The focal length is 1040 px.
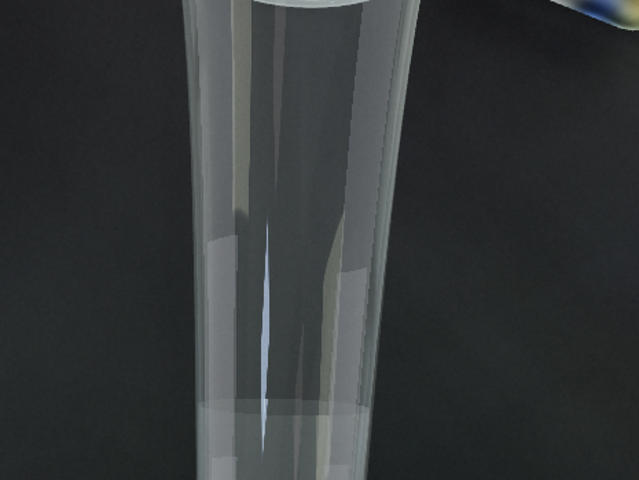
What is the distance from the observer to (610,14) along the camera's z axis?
21.7 cm

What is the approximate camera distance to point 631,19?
0.708 ft

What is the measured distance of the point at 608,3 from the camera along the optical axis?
213 mm

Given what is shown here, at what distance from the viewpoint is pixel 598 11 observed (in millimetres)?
217

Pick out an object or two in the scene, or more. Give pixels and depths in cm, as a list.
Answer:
- clear drinking glass [281, 195]: 16.3 cm
